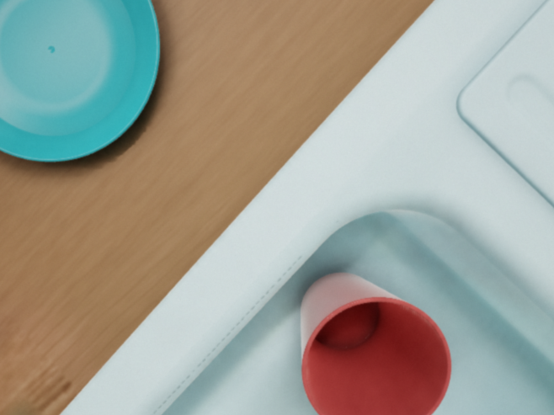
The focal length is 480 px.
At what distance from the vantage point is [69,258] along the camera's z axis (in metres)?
0.220

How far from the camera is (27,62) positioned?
0.208 m

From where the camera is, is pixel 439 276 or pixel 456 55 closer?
pixel 456 55

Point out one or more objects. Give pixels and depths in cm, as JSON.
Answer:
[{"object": "teal plate", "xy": [63, 44], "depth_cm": 20.8}, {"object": "red cup", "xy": [372, 331], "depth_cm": 18.7}]

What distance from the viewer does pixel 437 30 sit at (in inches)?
4.86

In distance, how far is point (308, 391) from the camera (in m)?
0.134

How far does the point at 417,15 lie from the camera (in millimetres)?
220

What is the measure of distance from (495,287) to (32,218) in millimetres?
194

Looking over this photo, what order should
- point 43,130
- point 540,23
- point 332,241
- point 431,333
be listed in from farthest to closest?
point 43,130 > point 332,241 > point 431,333 > point 540,23

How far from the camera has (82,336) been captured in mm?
224

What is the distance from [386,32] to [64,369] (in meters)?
0.218

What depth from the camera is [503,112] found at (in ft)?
0.398

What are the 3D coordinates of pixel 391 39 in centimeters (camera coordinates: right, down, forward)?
(5.0, -7.4, 22.0)

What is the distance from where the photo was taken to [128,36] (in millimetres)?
209

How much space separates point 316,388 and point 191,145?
12.3 cm

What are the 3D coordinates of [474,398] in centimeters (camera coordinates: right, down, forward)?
(7.8, 7.6, 19.5)

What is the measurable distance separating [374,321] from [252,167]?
0.087 m

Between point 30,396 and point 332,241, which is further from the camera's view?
point 30,396
